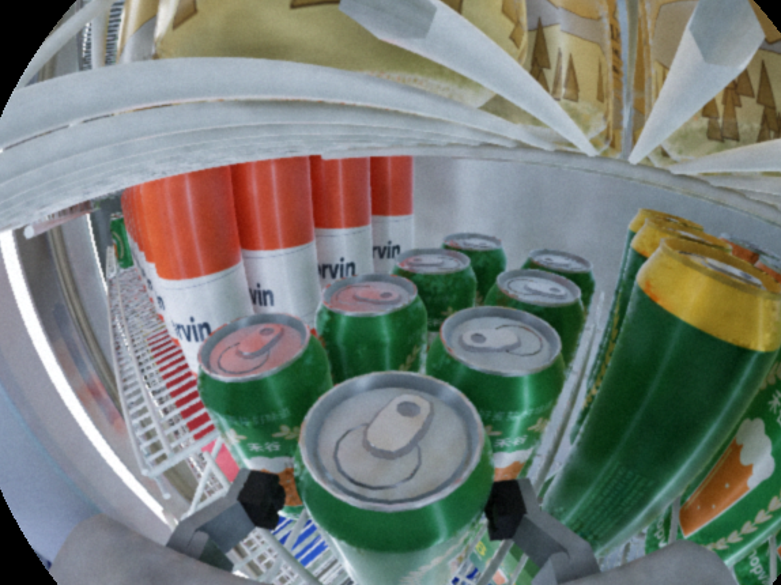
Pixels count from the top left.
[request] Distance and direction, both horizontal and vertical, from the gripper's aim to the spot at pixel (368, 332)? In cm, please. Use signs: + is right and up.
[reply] -1, +3
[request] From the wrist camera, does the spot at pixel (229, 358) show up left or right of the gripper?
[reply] left
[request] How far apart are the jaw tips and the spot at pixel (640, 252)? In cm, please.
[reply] 16
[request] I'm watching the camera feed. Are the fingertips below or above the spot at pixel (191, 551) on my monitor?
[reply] above
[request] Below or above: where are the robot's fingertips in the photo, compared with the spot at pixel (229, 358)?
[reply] below
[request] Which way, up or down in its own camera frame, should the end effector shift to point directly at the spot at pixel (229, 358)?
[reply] up
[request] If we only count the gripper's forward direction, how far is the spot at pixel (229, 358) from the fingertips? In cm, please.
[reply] 3
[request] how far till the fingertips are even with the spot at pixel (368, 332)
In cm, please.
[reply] 7
